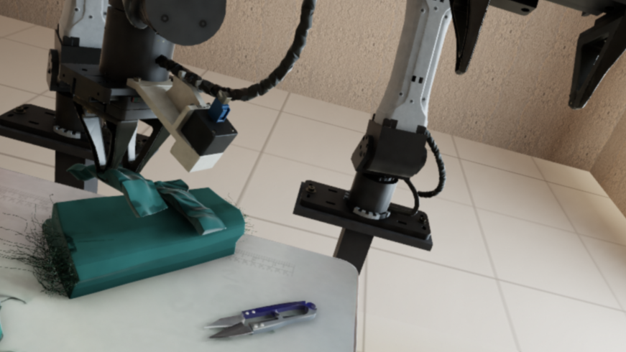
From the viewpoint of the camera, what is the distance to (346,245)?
29.96 inches

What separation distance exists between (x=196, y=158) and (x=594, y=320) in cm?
186.6

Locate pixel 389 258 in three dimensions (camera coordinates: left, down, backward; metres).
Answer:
(-0.285, 0.307, -1.829)

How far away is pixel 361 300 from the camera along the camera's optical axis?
63.18 inches

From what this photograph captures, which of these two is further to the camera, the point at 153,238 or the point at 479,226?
the point at 479,226

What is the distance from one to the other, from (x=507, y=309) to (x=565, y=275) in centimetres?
44.1

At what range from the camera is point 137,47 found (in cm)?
41.3

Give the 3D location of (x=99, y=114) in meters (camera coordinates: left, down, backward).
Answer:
(0.179, -0.052, -0.427)

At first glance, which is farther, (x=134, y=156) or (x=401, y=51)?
(x=401, y=51)

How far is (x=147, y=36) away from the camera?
0.412 m

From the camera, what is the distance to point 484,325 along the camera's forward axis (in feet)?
5.359

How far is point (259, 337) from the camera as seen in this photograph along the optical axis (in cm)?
49.8

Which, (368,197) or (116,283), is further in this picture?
(368,197)

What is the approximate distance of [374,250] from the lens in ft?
6.083

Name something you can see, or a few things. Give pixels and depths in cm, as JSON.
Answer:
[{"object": "thread snips", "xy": [261, 325], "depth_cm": 50.3}]

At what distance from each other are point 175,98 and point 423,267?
61.29 inches

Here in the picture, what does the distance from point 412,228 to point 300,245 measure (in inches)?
42.60

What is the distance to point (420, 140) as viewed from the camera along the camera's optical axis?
66.0 cm
